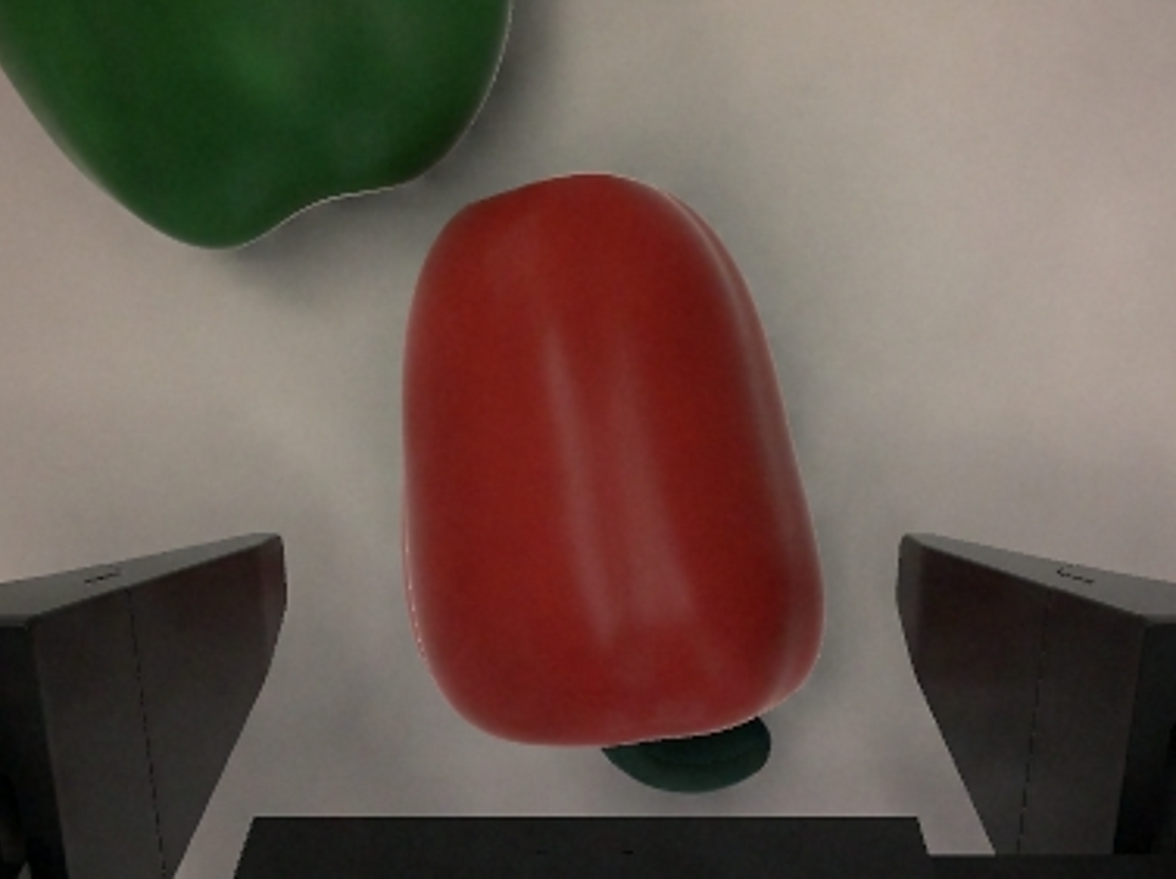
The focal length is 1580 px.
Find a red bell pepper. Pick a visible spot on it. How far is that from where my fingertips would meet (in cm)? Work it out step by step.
Where the fingertips would meet: at (591, 559), depth ≈ 21.3 cm
Red bell pepper: at (572, 409), depth ≈ 19.5 cm
Forward = object depth - fingertip depth = 19.5 - 21.3 = -1.8 cm
Right of the fingertips ≈ -0.2 cm
Down from the fingertips ≈ -2.0 cm
Total distance = √(forward² + right² + down²) = √((-1.8)² + (-0.2)² + (-2.0)²) = 2.7 cm
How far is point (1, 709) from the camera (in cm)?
14.1
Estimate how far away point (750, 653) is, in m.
0.20
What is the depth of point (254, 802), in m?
0.27
